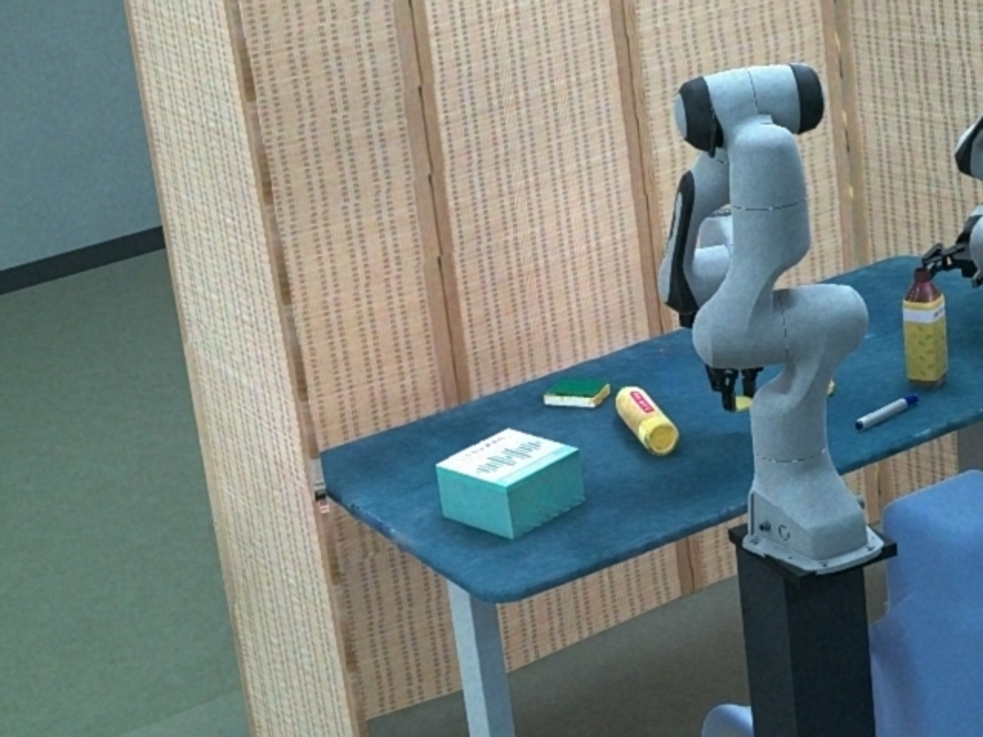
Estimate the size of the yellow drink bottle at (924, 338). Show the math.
True span ≈ 20.8 cm
Opposite edges: (921, 267), (927, 386)
Apparent span = √((927 - 921)² + (386 - 267)²) = 119 px
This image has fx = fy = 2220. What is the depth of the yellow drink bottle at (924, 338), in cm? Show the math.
Depth = focal length · true span / apparent span = 2220 · 20.8 / 119 = 388.0 cm
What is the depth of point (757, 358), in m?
3.233
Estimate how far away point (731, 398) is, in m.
3.714
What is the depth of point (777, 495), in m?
3.298
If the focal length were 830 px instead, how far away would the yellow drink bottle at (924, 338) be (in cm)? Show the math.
Depth = focal length · true span / apparent span = 830 · 20.8 / 119 = 145.1 cm
